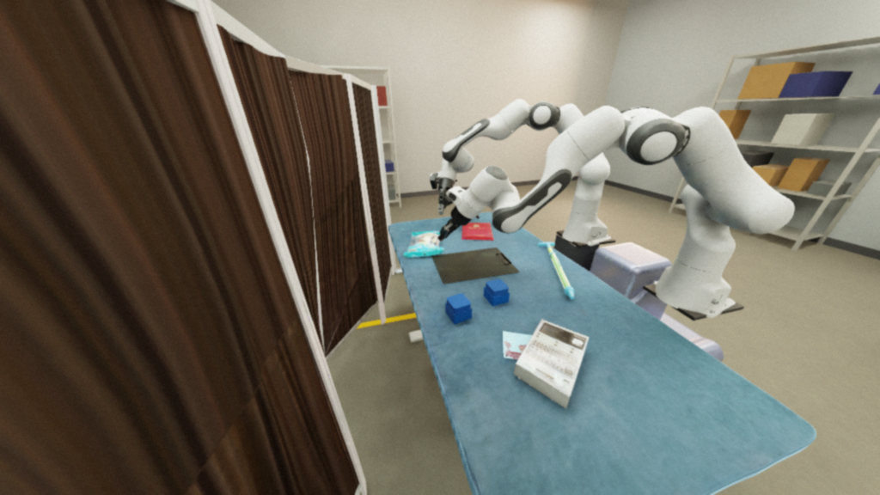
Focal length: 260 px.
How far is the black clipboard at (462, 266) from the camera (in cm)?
110.4
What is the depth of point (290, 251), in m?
0.583
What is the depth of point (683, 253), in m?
0.812
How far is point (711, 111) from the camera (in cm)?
61.0
